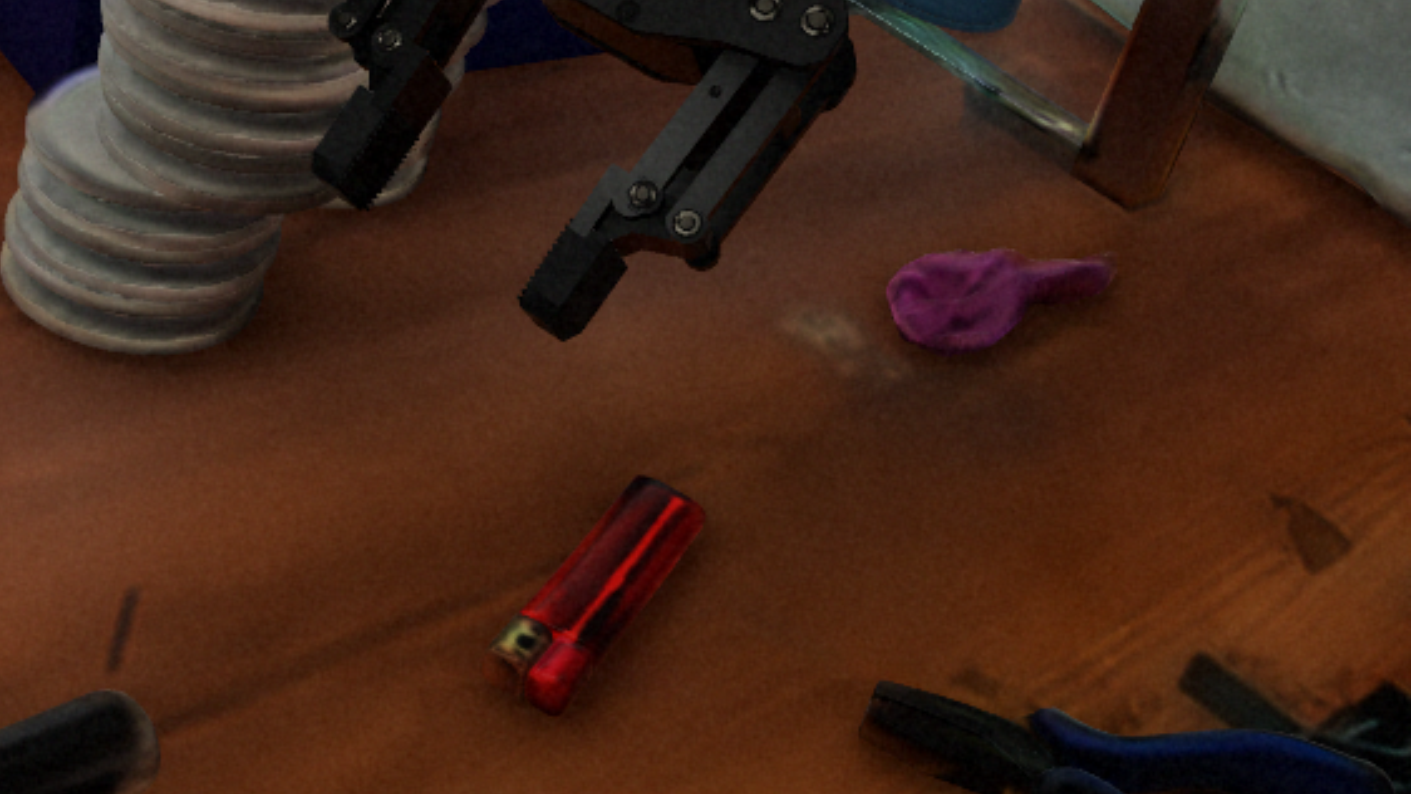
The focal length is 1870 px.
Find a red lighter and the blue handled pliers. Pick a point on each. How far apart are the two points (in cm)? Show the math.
Red lighter: pixel (536, 662), depth ≈ 40.9 cm
Blue handled pliers: pixel (1289, 770), depth ≈ 43.0 cm
Difference across the image ≈ 17.5 cm
Depth difference = 43.0 - 40.9 = 2.1 cm
Distance = √(difference across the image² + depth difference²) = √(17.5² + 2.1²) = 17.6 cm
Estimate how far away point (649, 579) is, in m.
0.44
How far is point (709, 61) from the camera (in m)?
0.35
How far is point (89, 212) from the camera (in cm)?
45.8
